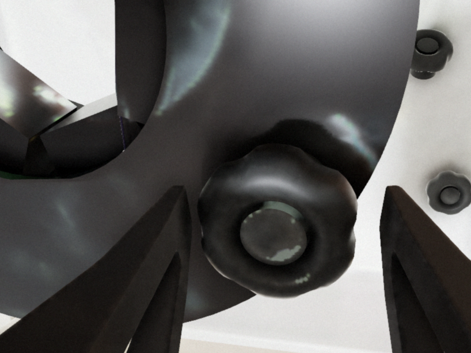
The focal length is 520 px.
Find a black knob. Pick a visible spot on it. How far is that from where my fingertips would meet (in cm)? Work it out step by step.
Where the fingertips would meet: pixel (285, 203), depth ~ 12.1 cm
Black knob: pixel (295, 211), depth ~ 10.8 cm
Ahead = object depth - fingertip depth = 10.8 - 12.1 = -1.3 cm
Right of the fingertips ~ 0.2 cm
Down from the fingertips ~ 0.1 cm
Total distance = sqrt(ahead**2 + right**2 + down**2) = sqrt((-1.3)**2 + 0.2**2 + 0.1**2) = 1.3 cm
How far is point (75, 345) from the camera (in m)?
0.07
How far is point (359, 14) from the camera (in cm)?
10.8
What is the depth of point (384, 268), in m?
0.12
